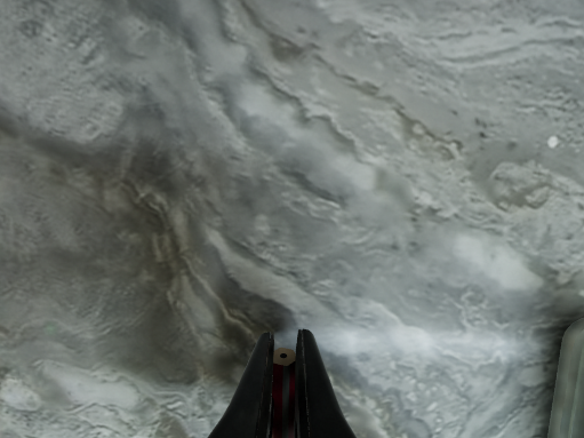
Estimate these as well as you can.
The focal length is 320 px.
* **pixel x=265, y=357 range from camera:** 0.087 meters.
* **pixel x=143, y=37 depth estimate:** 0.102 meters.
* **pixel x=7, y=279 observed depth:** 0.114 meters.
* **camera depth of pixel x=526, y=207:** 0.108 meters.
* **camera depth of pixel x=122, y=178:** 0.108 meters.
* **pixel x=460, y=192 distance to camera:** 0.107 meters.
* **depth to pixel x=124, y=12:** 0.100 meters.
